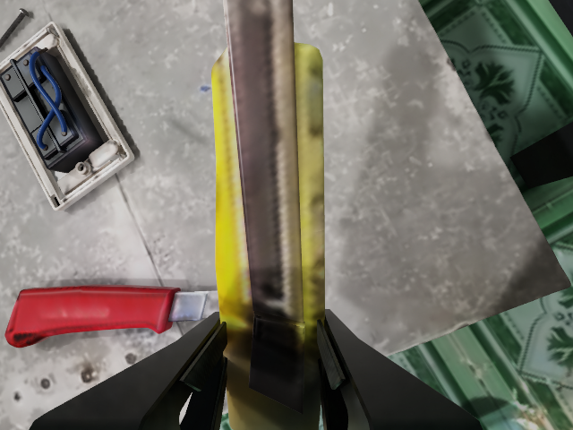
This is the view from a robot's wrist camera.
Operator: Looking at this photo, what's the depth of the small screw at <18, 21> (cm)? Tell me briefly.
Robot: About 30.2 centimeters.
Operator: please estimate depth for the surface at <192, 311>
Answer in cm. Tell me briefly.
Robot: 25.6 centimeters, roughly.
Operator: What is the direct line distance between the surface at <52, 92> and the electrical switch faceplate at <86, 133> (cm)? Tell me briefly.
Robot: My estimate is 3.7 centimeters.
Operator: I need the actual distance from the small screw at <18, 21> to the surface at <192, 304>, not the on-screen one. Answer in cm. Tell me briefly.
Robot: It's about 24.8 centimeters.
